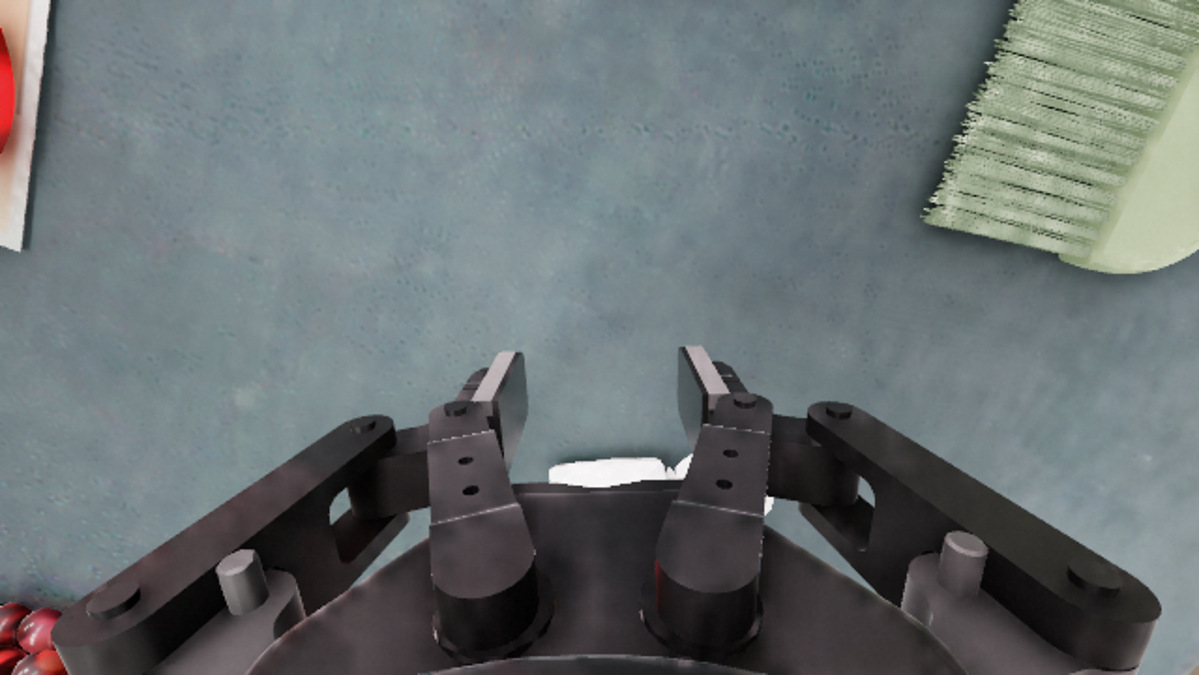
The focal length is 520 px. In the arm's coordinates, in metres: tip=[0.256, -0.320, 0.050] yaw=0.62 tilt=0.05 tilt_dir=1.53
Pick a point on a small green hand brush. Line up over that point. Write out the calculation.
Small green hand brush: at (1156, 188)
Where the gripper would land: (597, 331)
Error right in the image ≈ 0.204 m
Error up in the image ≈ 0.050 m
Image right, in the arm's axes = (cos(yaw), sin(yaw)) = (cos(0.62), sin(0.62)) = (0.814, 0.581)
Image up, in the arm's axes = (-sin(yaw), cos(yaw)) = (-0.581, 0.814)
Move = error right × image right + error up × image up = 0.204 × (0.814, 0.581) + 0.050 × (-0.581, 0.814) = (0.137, 0.159) m
New position = tip + move = (0.256, -0.320) + (0.137, 0.159) = (0.393, -0.161) m
Distance to move = √(0.137² + 0.159²) = 0.210 m
Lined up before the move (within 0.02 m)? 0.210 ≥ 0.02, so no
